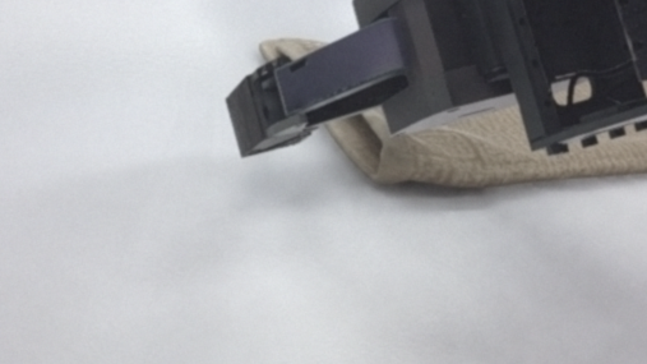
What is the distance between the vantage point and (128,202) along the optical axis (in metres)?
0.36

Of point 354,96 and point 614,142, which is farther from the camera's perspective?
point 614,142

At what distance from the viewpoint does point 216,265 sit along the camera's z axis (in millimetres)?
337

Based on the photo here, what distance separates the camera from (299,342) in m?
0.31

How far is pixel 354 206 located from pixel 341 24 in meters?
0.25

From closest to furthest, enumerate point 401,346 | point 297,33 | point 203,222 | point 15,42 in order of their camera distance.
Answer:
point 401,346 → point 203,222 → point 15,42 → point 297,33

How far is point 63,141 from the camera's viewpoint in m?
0.38

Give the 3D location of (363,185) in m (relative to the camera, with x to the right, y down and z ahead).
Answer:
(0.021, 0.002, 0.423)

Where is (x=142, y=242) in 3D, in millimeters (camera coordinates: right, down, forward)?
(-76, 25, 336)

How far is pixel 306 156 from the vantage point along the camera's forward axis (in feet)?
1.42

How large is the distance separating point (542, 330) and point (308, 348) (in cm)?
11.7

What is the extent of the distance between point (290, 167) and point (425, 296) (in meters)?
0.10

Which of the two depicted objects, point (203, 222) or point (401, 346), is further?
point (203, 222)

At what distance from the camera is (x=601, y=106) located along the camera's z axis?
10.04 inches

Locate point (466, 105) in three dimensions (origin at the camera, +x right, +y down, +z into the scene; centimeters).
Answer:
(4.8, -2.6, 26.6)

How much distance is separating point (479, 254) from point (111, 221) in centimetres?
17.9

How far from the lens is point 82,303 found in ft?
0.98

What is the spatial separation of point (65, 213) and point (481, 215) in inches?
8.53

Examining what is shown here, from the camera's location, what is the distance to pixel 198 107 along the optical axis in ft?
1.45

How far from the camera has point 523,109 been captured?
0.25 meters

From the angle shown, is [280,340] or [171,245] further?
[171,245]

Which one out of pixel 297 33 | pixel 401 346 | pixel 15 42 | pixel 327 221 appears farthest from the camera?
pixel 297 33

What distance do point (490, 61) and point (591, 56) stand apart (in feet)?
0.12
